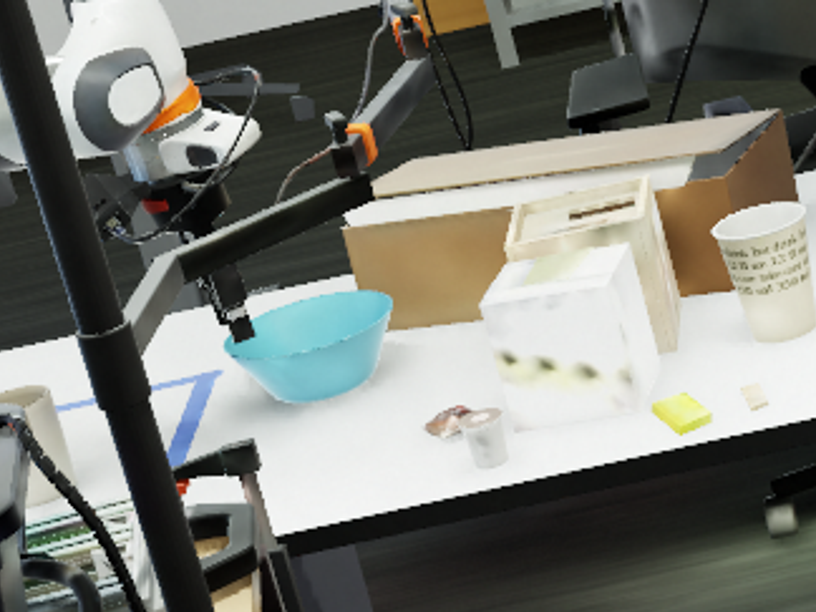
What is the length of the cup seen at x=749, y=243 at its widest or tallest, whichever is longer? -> 0.14 m
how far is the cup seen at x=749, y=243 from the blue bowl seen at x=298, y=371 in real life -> 0.49 m
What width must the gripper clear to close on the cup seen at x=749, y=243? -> 0.08 m
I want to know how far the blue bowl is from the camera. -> 3.55 m
